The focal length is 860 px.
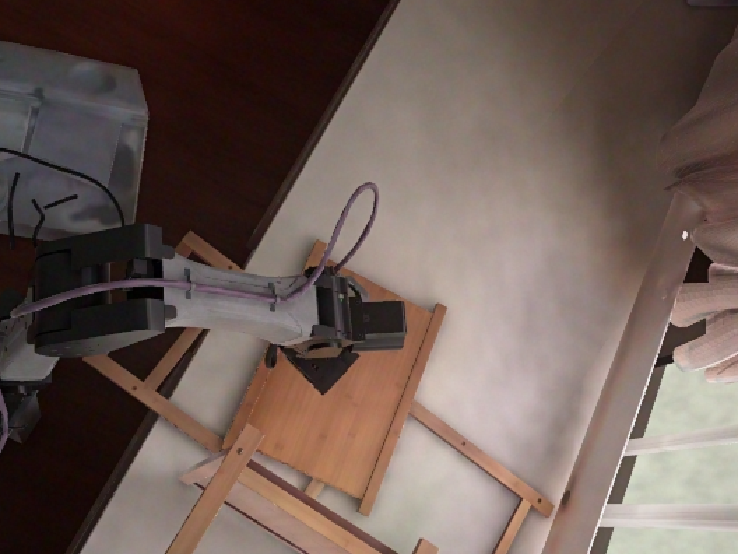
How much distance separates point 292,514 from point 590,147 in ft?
3.10

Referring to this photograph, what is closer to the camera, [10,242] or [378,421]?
[378,421]

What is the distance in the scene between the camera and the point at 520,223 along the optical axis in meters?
1.41

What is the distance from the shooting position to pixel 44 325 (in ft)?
2.34

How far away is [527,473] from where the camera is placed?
1.29 metres

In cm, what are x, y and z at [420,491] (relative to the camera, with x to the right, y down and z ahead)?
(7.3, 30.6, 122.7)

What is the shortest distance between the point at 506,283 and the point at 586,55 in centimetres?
48.6

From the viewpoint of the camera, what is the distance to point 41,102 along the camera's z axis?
163.0 cm

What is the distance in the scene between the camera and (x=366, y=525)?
3.896ft

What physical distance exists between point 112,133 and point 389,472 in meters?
0.88

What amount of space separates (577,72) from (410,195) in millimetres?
433

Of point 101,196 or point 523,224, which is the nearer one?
point 523,224

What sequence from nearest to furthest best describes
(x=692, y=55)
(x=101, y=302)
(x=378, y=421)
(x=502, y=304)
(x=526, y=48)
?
(x=101, y=302) → (x=378, y=421) → (x=502, y=304) → (x=526, y=48) → (x=692, y=55)

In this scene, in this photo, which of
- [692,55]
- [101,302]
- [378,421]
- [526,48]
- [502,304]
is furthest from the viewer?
[692,55]

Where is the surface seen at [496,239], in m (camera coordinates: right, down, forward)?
(0.206, -0.060, 1.387)

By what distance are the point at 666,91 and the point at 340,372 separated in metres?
0.93

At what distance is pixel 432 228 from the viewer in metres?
1.35

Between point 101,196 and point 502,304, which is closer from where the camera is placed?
point 502,304

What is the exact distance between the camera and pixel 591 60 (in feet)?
5.12

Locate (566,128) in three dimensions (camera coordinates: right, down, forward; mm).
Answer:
(344, -259, 1499)

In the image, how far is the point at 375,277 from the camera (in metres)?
1.29

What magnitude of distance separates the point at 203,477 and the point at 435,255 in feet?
1.71

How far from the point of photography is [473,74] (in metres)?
1.46
